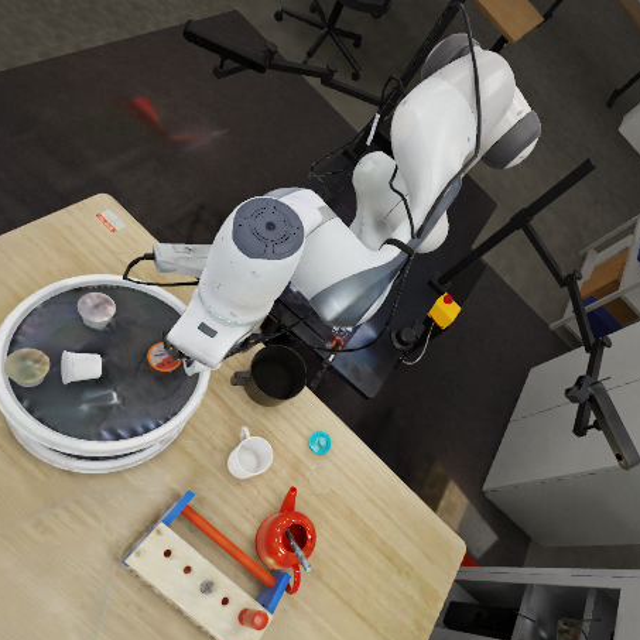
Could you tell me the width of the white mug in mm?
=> About 77 millimeters
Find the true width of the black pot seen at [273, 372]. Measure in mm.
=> About 142 millimeters
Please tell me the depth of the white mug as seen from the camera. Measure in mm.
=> About 946 millimeters
